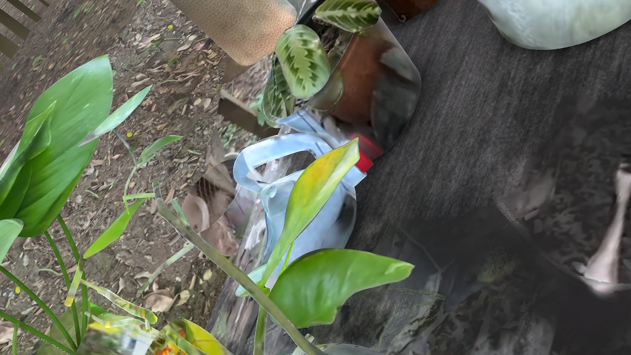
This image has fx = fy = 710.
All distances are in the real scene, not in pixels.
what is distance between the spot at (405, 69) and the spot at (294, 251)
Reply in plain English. Straight line: 22.3 centimeters.
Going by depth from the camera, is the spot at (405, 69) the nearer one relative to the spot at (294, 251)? no
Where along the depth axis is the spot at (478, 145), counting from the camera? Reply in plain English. 61.4 centimeters from the camera.
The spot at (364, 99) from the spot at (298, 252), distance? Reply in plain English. Roughly 16.0 centimeters in a straight line.
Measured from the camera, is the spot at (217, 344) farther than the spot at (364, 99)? no
